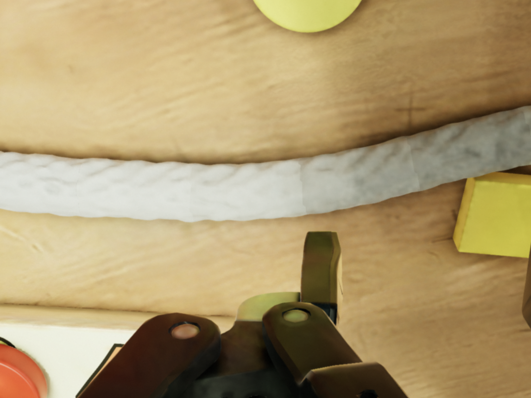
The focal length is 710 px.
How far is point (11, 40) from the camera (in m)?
0.219
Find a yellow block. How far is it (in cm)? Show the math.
Pixel: (511, 214)
Endpoints: (508, 256), (516, 173)
Size in the image = √((516 - 508)² + (256 - 173)²) = 83 px
Actual size ≈ 2.8 cm
Distance from the camera = focal length · actual size / size in the image = 710 · 2.8 / 83 = 24.0 cm
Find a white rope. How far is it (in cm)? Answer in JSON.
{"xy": [323, 173], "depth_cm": 22.3}
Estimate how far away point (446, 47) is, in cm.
21.9
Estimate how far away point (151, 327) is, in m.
0.118
